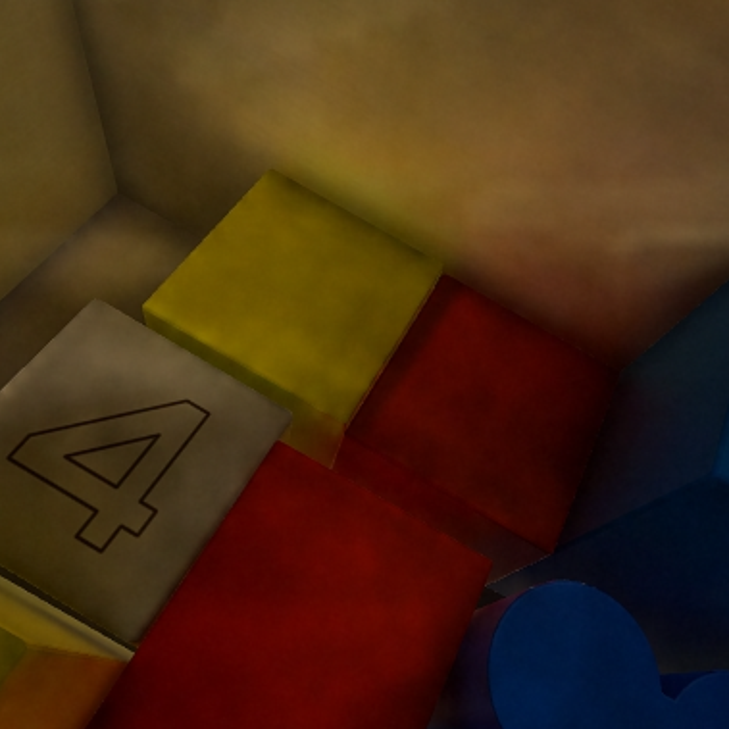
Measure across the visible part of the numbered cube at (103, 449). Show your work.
True size ≈ 2.9 cm
Edges: (25, 578), (170, 340)
Size in pixels = √((170 − 25)² + (578 − 340)²) = 279 px
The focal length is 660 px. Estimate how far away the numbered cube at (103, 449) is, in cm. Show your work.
Distance from the camera = focal length × true size ÷ size in pixels = 660 × 2.9 ÷ 279 = 6.9 cm
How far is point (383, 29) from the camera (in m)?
0.071
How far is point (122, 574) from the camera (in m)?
0.068
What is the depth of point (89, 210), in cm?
11.7
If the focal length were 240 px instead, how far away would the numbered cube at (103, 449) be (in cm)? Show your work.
Distance from the camera = focal length × true size ÷ size in pixels = 240 × 2.9 ÷ 279 = 2.5 cm
